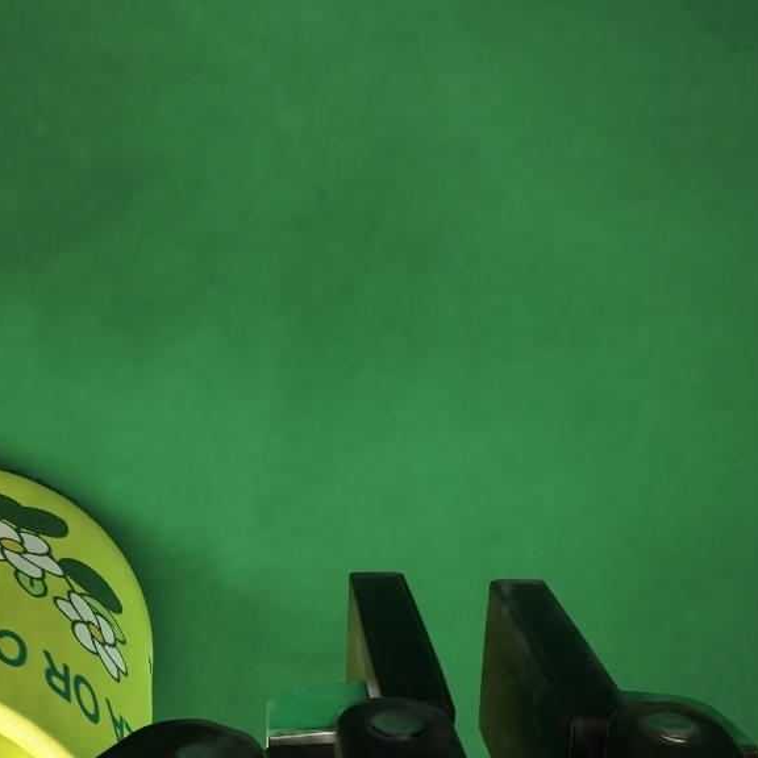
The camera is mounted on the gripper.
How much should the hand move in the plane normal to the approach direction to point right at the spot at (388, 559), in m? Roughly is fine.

right by 0.01 m, down by 0.03 m

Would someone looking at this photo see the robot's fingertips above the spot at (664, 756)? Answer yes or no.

yes

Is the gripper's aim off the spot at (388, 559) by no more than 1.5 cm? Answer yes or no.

no

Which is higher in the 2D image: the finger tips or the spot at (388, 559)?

the spot at (388, 559)

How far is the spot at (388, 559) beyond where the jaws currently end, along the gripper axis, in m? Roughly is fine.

0.10 m

